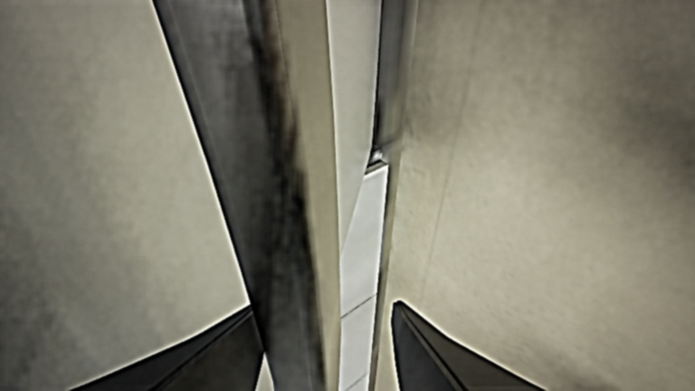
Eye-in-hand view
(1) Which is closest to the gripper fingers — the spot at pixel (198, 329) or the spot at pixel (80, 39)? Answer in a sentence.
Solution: The spot at pixel (198, 329) — that one's closer.
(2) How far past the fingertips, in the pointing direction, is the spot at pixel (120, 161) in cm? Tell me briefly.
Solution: About 1.7 centimetres.
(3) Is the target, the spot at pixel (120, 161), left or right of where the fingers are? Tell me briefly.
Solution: Left, that's it.
